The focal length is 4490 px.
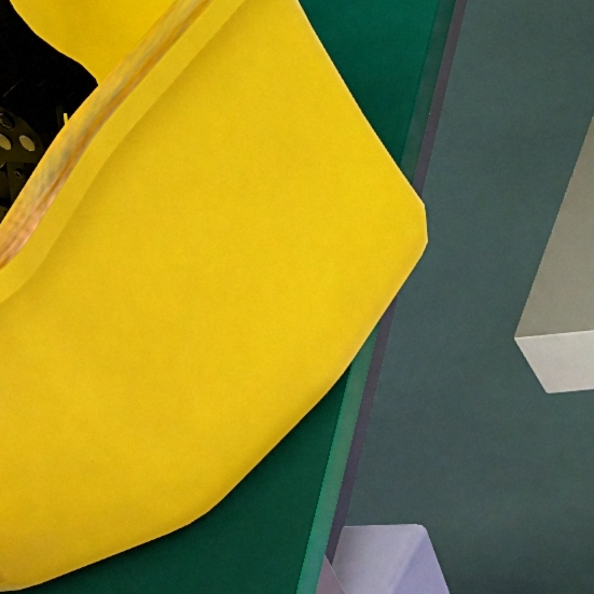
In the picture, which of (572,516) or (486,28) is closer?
(572,516)

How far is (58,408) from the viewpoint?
1.20 meters

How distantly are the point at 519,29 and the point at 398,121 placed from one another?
126.5 cm

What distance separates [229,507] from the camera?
1.25 m

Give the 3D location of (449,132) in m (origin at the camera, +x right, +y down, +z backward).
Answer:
(0.087, -0.094, -2.567)

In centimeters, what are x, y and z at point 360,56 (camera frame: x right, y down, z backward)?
(2.0, -7.5, -139.6)

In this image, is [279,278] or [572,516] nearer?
[279,278]

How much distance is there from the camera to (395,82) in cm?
138.1

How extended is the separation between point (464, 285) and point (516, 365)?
8.2cm

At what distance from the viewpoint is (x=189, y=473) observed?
1.24 metres

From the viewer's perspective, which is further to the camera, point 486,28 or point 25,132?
point 486,28

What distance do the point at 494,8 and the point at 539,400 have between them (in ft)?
1.17

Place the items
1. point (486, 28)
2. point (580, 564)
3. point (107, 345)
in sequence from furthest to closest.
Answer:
point (486, 28) → point (580, 564) → point (107, 345)

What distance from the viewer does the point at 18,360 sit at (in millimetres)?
1188

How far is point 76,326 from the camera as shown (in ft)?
3.93

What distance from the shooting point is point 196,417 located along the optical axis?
4.060 feet

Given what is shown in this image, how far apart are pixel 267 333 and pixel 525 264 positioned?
121.0cm

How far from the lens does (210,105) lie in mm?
1243

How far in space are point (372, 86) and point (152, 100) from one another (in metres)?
0.18

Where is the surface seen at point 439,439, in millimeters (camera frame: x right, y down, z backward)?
(75, 75, -2367)

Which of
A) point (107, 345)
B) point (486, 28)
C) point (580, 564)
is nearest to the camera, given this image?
point (107, 345)

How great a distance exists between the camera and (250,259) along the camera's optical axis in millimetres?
1252
